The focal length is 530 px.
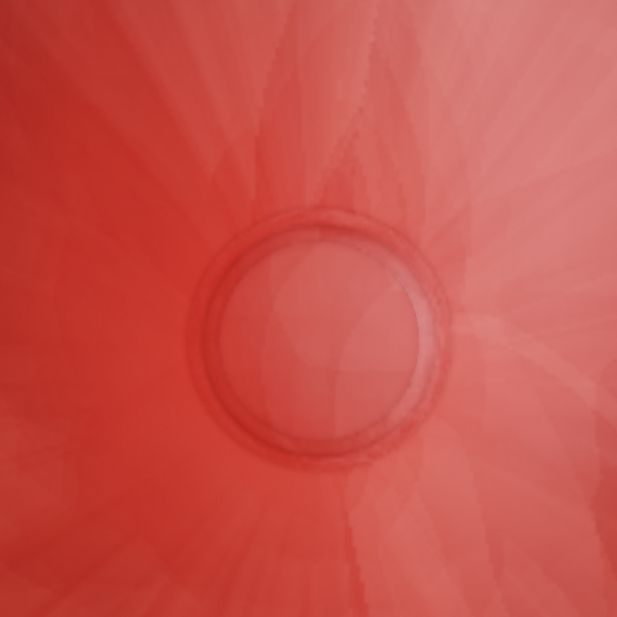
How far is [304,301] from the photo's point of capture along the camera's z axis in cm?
12.0

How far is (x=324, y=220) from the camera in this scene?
12.1 centimetres

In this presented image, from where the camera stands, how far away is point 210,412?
0.11 meters

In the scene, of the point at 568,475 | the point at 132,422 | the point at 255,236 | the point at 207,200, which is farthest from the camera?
the point at 255,236

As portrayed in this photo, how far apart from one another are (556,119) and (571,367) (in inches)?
1.20

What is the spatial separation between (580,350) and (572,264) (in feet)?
0.04

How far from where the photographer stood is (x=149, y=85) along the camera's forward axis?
0.07 m

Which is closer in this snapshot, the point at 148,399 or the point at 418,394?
the point at 148,399

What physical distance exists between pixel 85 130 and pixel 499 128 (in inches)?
2.18

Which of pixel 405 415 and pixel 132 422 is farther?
pixel 405 415

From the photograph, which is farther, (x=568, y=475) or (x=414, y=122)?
(x=414, y=122)

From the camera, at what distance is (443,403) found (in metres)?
0.10

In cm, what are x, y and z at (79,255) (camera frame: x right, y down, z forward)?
(-3.3, -0.7, 7.4)

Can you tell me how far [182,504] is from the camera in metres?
0.07

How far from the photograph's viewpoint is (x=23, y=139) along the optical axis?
60 mm

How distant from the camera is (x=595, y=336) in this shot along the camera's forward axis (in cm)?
6.3

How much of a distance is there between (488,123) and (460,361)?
49mm

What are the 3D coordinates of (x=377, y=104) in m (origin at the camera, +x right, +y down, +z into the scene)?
(0.011, -0.032, 0.083)

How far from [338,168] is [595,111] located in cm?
5.2

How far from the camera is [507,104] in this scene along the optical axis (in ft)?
0.23

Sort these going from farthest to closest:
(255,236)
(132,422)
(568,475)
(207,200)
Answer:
(255,236)
(207,200)
(132,422)
(568,475)

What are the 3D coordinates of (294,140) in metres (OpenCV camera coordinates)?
(-0.002, -0.030, 0.094)
